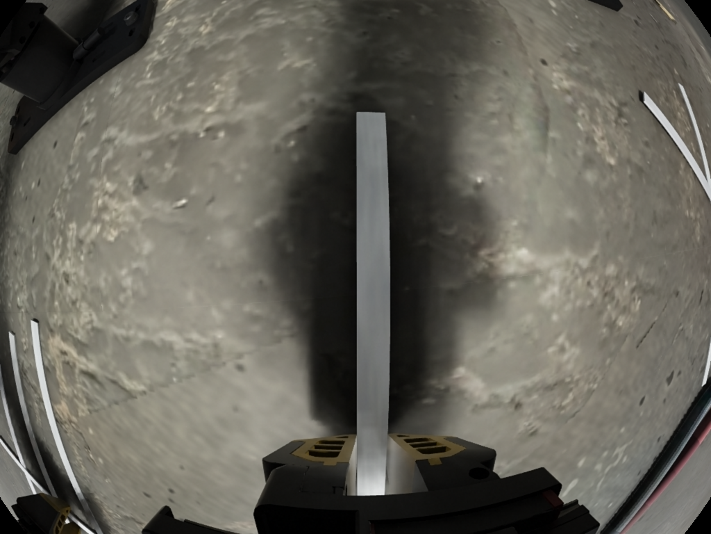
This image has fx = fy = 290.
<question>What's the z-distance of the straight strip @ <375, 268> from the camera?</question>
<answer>~12.4 centimetres</answer>
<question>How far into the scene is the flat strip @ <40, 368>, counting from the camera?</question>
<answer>~12.9 centimetres</answer>
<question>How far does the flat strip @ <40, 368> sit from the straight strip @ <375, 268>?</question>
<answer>~28.4 centimetres</answer>
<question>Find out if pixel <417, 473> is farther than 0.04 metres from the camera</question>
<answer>yes</answer>
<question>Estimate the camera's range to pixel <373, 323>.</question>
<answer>~12.2 centimetres</answer>
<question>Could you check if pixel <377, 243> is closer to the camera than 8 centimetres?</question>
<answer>no</answer>
